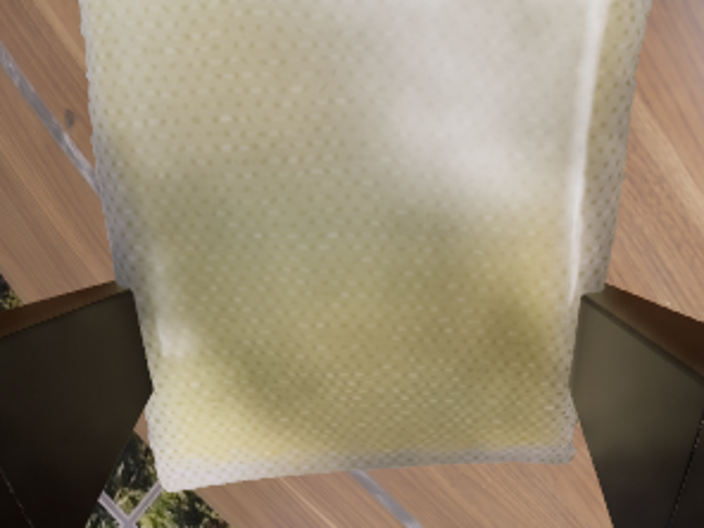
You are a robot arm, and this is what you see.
Give the 3D distance separating the point at (686,505) and the point at (605,460). Report lengths in cm. 2.5
Which one's further back, the point at (403,367) or the point at (686,505)? point at (403,367)
How far do you reckon the point at (243,17) is from the point at (617,424)? Report lengths in cm. 6.9
camera to the point at (331,22) distance pls
Report lengths in cm. 8.0
